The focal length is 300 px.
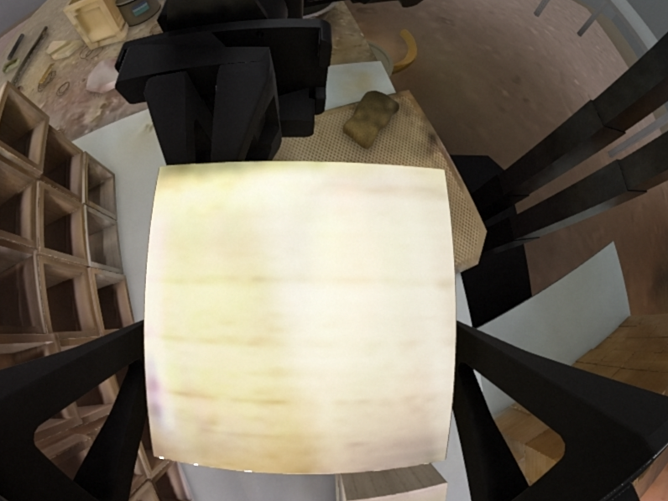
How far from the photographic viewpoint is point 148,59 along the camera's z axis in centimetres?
9.3

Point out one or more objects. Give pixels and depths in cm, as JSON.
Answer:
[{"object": "wooden box", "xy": [82, 9], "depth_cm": 33.9}, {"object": "grid box", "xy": [6, 302], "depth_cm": 17.6}]

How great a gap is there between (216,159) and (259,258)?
5.2 cm

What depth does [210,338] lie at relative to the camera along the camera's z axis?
0.07 metres

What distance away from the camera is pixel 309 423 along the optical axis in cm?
6.9

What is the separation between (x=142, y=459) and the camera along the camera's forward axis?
0.24 meters

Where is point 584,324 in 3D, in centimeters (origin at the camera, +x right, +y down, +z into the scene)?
(75.3, 21.6, 66.9)

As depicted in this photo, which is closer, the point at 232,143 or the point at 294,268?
the point at 294,268

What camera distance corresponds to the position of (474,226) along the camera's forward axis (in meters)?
0.41

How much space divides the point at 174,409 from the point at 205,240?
0.05 meters

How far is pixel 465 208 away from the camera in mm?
417

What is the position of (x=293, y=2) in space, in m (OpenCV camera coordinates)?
(-0.020, -0.143, 0.131)

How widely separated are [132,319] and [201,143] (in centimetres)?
34.3

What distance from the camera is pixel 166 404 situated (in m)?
0.07

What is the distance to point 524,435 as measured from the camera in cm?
45.6

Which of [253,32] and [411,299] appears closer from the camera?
[411,299]

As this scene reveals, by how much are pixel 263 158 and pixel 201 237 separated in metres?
0.08
